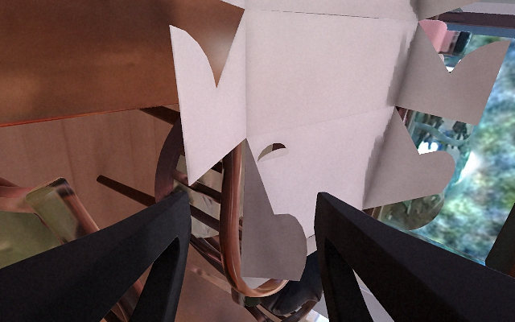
- Give the sideways, vertical and forward/back distances from the fingertips to the surface at (269,106). Use cm.
= 0.9 right; 0.5 up; 9.5 forward
- How far do I shift left or right to line up with the surface at (383,114)? Use cm.
= 11.1 right
- How far forward must the end effector still travel before its fingertips draw level with the surface at (376,151)? Use cm.
= 17.2
- How much further along its pointing direction must the tool tip go to reach the level of the surface at (383,114)? Use cm.
= 16.8
